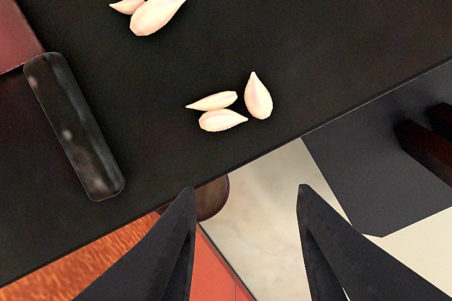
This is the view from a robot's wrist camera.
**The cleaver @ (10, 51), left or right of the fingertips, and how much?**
15.6 centimeters to the left or so.

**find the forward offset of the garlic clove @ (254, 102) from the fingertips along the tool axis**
The garlic clove @ (254, 102) is 9.8 centimeters ahead.

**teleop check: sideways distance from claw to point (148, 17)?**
Just about 5.8 centimeters to the left.

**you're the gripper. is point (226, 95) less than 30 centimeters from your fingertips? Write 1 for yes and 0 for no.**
1

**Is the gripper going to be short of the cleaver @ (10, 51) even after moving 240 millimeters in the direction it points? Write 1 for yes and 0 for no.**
0

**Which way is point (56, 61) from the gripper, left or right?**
Left, that's it.

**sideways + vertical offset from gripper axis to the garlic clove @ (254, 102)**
Move the gripper 1.0 centimeters to the right and 1.1 centimeters down.

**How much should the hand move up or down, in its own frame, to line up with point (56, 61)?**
The up/down offset of point (56, 61) from the tool axis, in the end effector's frame, is 1.7 centimeters up.

